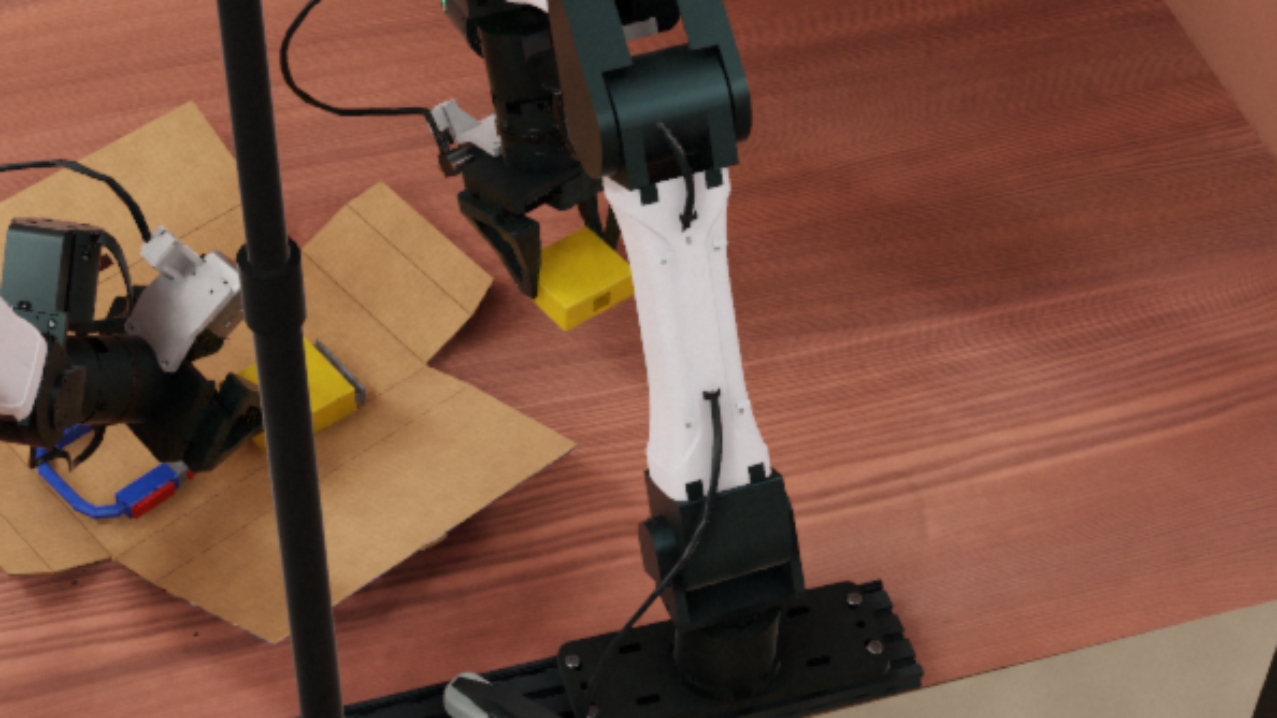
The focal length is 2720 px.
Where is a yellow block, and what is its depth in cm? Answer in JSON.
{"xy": [587, 267], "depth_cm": 185.7}
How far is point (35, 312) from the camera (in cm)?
164.5
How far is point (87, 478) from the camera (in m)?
1.829
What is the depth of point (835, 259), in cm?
197.7
